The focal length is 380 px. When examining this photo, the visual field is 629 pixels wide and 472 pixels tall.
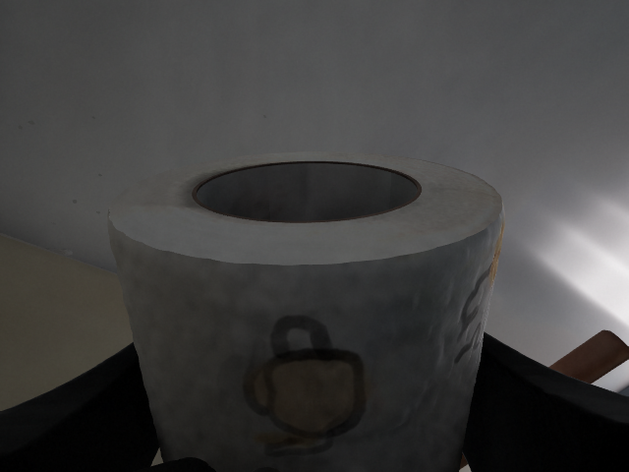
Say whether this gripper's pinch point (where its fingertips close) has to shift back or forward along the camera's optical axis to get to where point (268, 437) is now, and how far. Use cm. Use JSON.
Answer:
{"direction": "back", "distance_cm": 6.2}

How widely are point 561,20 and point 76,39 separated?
49.7cm

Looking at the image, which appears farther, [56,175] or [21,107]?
[56,175]

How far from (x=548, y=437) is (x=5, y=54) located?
1.242 feet

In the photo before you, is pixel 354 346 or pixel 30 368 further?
pixel 30 368

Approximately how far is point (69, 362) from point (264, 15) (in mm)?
332

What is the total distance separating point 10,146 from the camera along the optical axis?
1.031 feet

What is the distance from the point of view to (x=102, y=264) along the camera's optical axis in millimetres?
413

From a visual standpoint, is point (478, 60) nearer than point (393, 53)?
No

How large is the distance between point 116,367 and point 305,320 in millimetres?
60

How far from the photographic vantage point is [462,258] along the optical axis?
0.056 m

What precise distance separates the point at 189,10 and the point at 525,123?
1.455ft

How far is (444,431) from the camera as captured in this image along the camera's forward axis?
0.232ft

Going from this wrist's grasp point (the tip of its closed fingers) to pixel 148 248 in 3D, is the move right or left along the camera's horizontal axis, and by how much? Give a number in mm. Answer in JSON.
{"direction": "left", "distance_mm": 21}

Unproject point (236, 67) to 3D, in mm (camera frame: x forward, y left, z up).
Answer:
(341, 70, 151)

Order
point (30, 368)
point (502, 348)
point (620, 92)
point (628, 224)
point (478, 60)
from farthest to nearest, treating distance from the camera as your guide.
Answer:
point (628, 224)
point (620, 92)
point (478, 60)
point (30, 368)
point (502, 348)

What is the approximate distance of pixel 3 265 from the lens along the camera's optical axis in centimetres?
33.3

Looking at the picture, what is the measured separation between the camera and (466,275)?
0.057 meters

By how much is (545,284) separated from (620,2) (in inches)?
22.94

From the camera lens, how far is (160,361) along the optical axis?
64 mm

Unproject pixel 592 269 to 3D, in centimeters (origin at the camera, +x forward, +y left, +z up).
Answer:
(90.4, -65.7, -8.0)

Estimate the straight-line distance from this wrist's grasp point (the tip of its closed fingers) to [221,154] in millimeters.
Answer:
303

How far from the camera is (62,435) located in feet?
0.201

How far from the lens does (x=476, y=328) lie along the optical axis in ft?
0.221

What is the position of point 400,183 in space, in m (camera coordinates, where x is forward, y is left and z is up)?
(0.093, -0.021, 0.013)

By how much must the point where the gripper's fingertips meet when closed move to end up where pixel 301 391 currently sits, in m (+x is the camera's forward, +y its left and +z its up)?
(-0.066, -0.001, 0.012)

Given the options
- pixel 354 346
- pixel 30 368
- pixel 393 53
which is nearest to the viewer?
pixel 354 346
